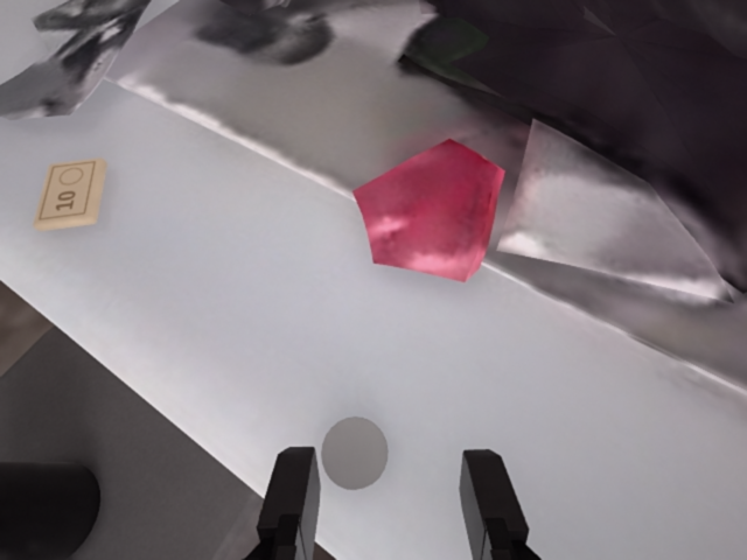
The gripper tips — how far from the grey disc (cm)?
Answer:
4.0
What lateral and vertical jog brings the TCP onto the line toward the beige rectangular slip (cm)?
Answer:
left 14.2, up 4.3
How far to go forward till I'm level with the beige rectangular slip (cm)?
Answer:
11.4
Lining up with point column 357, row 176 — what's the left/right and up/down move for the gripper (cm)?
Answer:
left 1.1, up 4.7
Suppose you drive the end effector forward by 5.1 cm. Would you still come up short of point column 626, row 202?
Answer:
Yes.
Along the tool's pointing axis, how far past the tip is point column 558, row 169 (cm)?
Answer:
11.5
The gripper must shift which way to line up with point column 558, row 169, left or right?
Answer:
right
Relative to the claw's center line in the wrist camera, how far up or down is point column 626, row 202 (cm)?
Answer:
up 4.1
